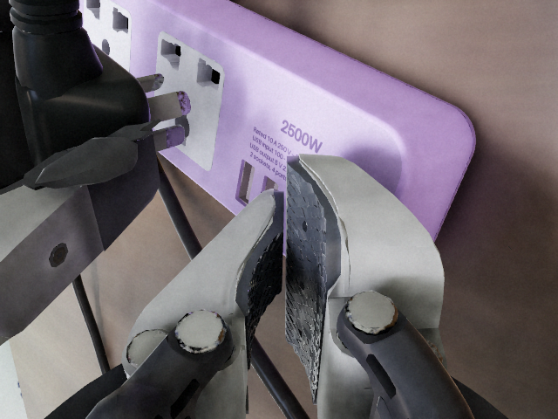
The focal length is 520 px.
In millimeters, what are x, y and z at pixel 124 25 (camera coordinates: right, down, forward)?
(-54, -64, 184)

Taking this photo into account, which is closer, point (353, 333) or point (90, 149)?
point (353, 333)

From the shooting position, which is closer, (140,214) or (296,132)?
(296,132)

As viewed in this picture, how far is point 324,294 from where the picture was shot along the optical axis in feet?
0.292

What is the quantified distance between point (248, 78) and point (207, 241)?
0.355 ft

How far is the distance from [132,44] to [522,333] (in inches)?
5.78

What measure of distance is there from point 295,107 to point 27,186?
62 mm

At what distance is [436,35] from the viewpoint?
0.430 feet

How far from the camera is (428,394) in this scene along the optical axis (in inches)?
2.69

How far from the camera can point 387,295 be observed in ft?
0.290

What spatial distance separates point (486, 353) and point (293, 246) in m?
0.071

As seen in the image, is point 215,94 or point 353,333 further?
point 215,94

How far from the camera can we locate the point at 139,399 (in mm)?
69

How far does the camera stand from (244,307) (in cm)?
9.7

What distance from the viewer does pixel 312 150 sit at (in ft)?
0.419

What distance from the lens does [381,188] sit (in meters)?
0.092

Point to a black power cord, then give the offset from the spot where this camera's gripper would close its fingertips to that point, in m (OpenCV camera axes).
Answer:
[282,400], offset (0.000, 0.065, 0.036)

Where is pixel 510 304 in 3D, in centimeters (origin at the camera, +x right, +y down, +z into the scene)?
(6.0, 2.4, 13.5)
